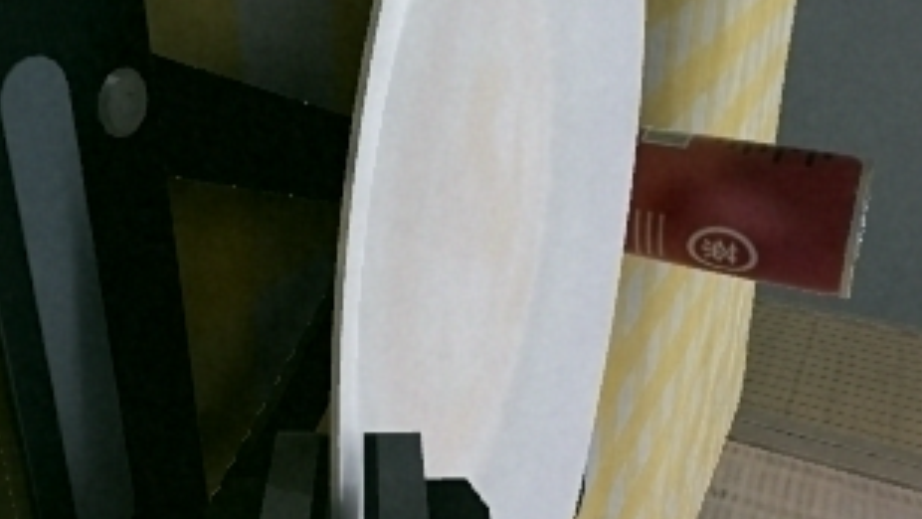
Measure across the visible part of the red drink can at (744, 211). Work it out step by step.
True span: about 4.8 cm
Endpoints: (734, 276), (756, 143)
Apparent span = sqrt((756 - 734)^2 + (276 - 143)^2) = 135 px
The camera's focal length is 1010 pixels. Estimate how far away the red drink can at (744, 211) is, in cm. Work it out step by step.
Depth = focal length * true span / apparent span = 1010 * 4.8 / 135 = 35.9 cm
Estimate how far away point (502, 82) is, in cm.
20.5
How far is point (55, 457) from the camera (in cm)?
11.2
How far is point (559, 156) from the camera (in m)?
0.260
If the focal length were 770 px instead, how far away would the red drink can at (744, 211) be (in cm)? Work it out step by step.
Depth = focal length * true span / apparent span = 770 * 4.8 / 135 = 27.4 cm
